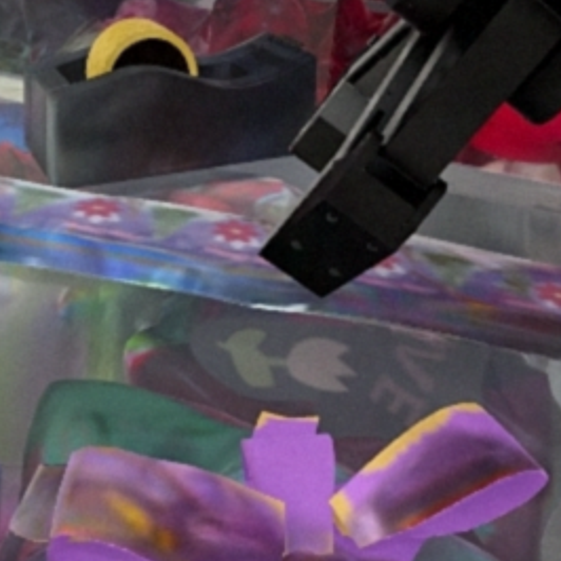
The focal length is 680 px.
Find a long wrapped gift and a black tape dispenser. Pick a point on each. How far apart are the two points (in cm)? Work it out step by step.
Long wrapped gift: pixel (62, 241), depth ≈ 25.5 cm
Black tape dispenser: pixel (68, 108), depth ≈ 29.6 cm
Gap in the image plane ≈ 6.1 cm
Depth gap = 29.6 − 25.5 = 4.1 cm
Total distance = √(gap in the image plane² + depth gap²) = √(6.1² + 4.1²) = 7.3 cm
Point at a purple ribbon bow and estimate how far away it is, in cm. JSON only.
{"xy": [315, 536], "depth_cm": 13.2}
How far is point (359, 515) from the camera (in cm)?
13.2
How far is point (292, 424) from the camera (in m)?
0.195
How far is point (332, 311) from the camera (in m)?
0.247
